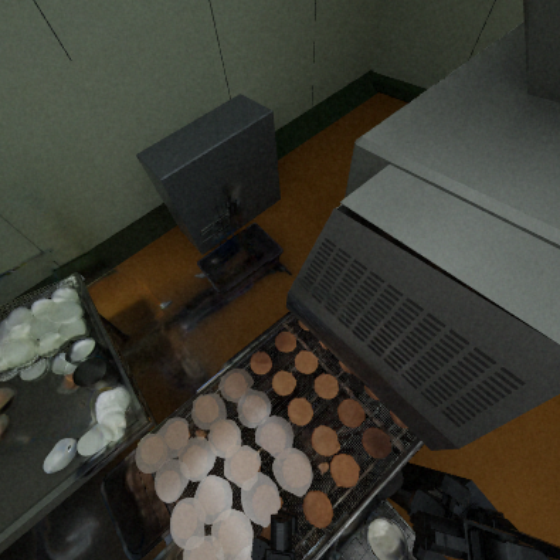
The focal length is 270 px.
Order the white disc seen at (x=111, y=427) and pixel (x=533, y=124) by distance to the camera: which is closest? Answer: Pixel (x=533, y=124) sits closer.
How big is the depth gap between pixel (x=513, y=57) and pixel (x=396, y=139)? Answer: Something like 17.2cm.
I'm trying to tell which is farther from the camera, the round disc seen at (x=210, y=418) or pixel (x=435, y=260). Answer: The round disc seen at (x=210, y=418), I'd say.
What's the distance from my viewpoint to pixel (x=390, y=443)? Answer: That's 95.2cm.
